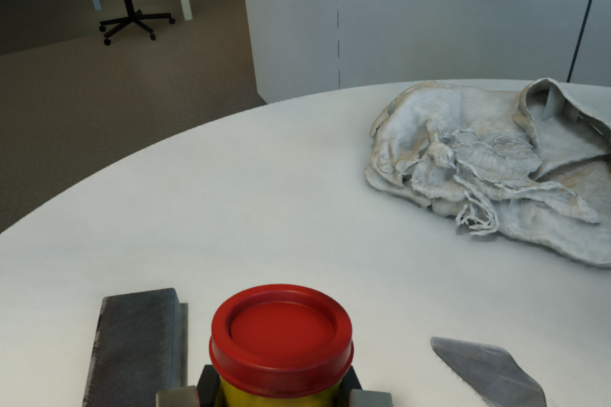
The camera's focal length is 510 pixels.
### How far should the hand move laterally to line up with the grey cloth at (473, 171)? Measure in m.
Probably 0.146 meters to the right.

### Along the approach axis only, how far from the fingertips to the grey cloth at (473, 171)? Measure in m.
About 0.219 meters, forward only.

